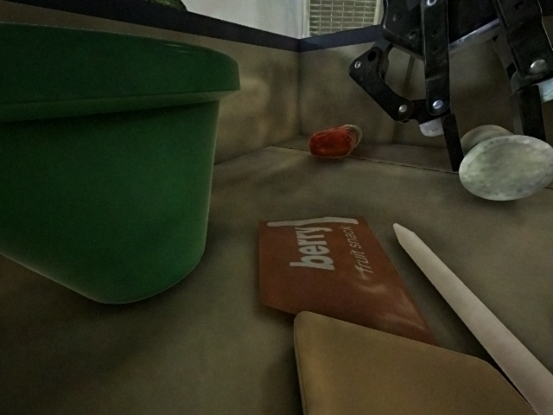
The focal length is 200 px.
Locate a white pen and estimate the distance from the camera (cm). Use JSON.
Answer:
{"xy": [438, 272], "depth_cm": 6.6}

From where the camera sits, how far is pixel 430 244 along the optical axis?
0.088 m

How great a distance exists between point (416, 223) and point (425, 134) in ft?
0.254

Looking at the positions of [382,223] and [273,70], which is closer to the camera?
[382,223]

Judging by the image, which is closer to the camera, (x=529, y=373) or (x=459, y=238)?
(x=529, y=373)

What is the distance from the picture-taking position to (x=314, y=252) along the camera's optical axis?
0.078m

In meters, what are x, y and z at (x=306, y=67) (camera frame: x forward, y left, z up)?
(0.254, -0.037, 0.176)

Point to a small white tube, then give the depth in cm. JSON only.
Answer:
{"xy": [529, 159], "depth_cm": 9.8}

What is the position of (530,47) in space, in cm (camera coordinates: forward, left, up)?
(10.1, -12.7, 8.0)

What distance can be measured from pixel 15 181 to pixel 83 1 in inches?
5.63

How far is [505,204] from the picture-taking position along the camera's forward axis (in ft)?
0.368

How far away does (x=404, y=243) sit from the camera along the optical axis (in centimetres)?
8.1

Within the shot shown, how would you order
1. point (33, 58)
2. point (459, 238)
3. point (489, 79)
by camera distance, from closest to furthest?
point (33, 58), point (459, 238), point (489, 79)

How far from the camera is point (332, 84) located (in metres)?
0.244

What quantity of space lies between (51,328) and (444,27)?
0.736 feet

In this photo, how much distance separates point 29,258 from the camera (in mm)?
45

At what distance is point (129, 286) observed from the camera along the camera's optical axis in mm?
61

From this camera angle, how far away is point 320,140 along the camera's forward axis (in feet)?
0.589

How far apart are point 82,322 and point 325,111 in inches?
11.21
